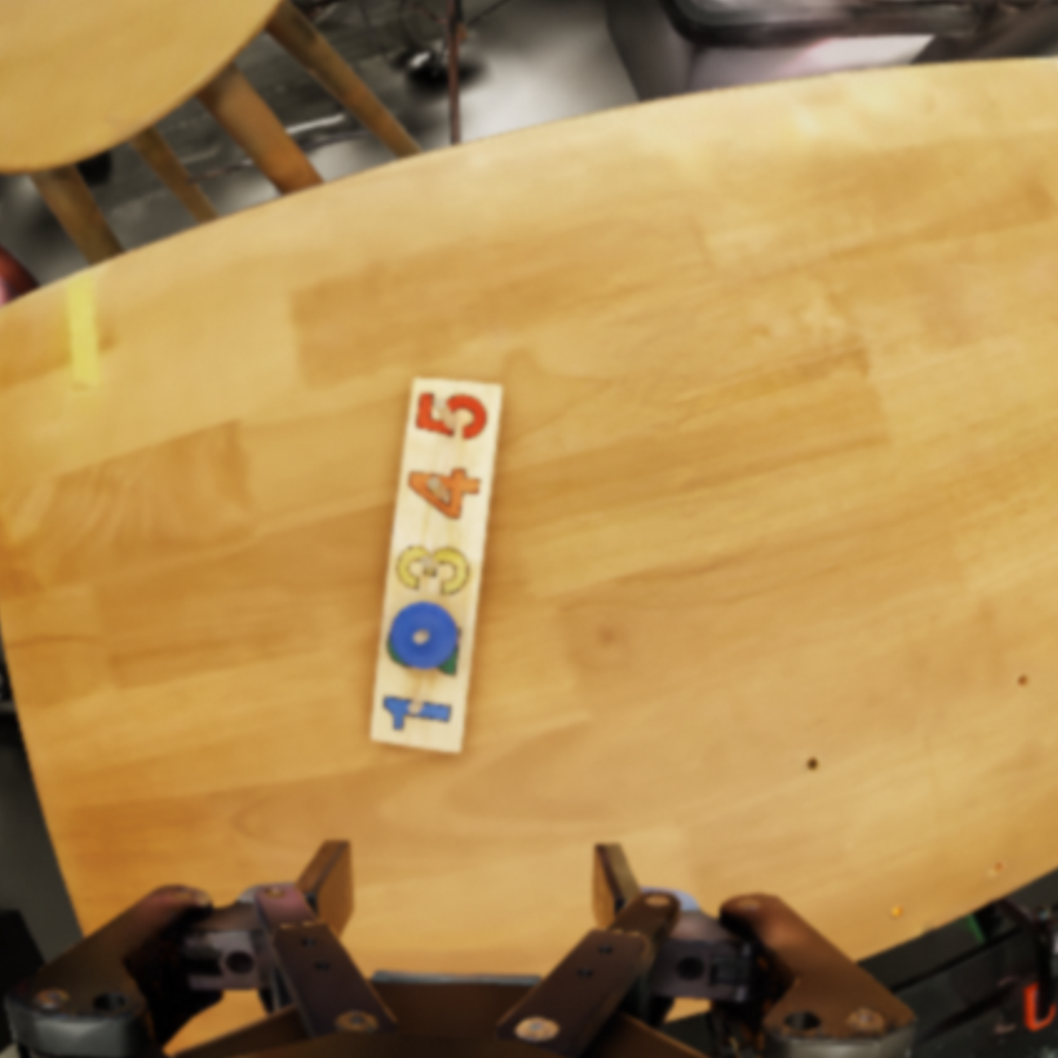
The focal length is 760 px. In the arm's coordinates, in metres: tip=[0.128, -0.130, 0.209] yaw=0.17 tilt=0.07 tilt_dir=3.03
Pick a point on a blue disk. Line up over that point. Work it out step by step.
Blue disk: pixel (424, 620)
Where the gripper would land: (518, 711)
Gap right in the picture ≈ -0.051 m
Gap up in the picture ≈ 0.054 m
Picture right, in the arm's axes = (cos(yaw), sin(yaw)) = (cos(0.17), sin(0.17)) = (0.986, 0.169)
Picture up, in the arm's axes = (-sin(yaw), cos(yaw)) = (-0.169, 0.986)
Move = gap right · picture right + gap up · picture up = -0.051 · (0.986, 0.169) + 0.054 · (-0.169, 0.986) = (-0.059, 0.045) m
Goal = tip + move = (0.128, -0.130) + (-0.059, 0.045) = (0.069, -0.085) m
Length of the move = √((-0.059)² + 0.045²) = 0.074 m
Already lined up (within 0.02 m)? 0.074 ≥ 0.02, so no
